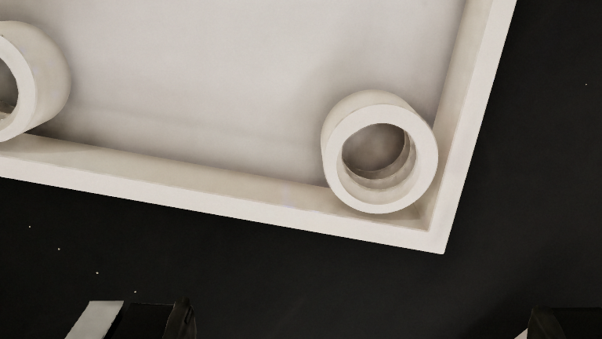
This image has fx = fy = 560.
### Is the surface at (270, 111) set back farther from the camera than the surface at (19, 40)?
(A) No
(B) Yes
B

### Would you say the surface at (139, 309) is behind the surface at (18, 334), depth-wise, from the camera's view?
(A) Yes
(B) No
B

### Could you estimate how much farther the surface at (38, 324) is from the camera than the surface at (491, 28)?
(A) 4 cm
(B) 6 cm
B

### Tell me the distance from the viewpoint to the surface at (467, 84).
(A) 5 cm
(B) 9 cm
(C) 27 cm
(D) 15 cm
D

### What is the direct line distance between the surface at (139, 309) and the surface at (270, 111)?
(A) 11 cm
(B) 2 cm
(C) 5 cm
A

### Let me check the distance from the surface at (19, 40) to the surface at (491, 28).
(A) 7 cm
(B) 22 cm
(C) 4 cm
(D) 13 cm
D

